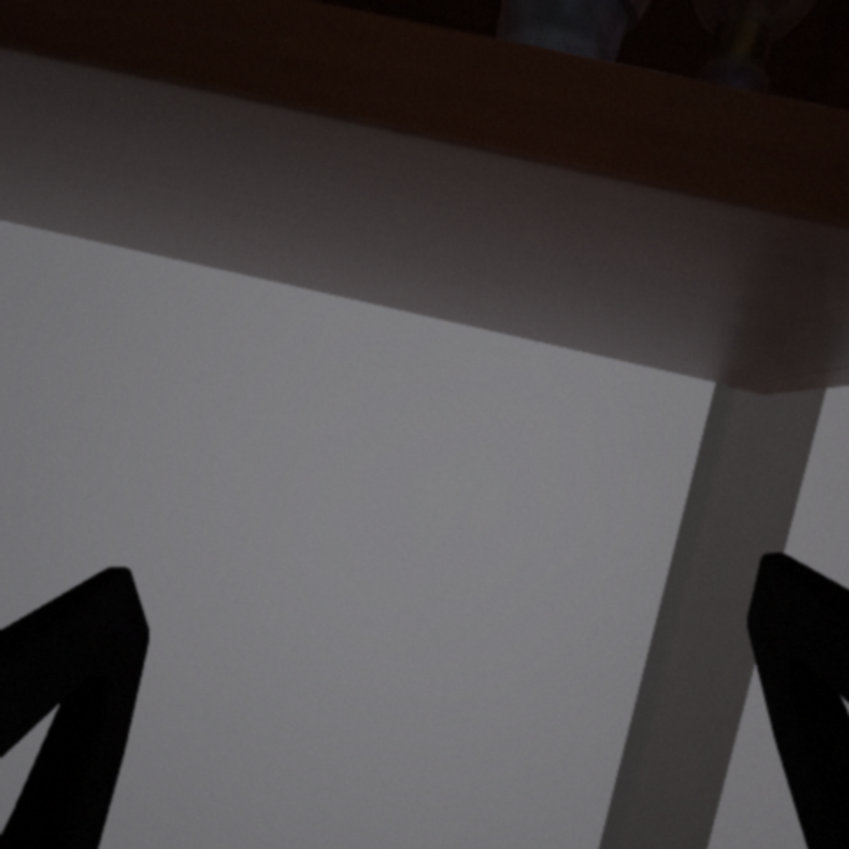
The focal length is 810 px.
lateral offset of the spot at 763,27 from the gripper fingers? I need it in inches. Answer: Right by 4.7 inches.
tcp to the spot at 565,37 along the approach axis, how far
I need it in inches. Answer: Approximately 6.8 inches.
I need the approach-axis distance from the fingertips to the spot at 763,27. I need it in inches. Answer: Approximately 9.9 inches.
Is the separation between the spot at 549,14 and the tool tip below 4 inches? (Y/N) Answer: N.
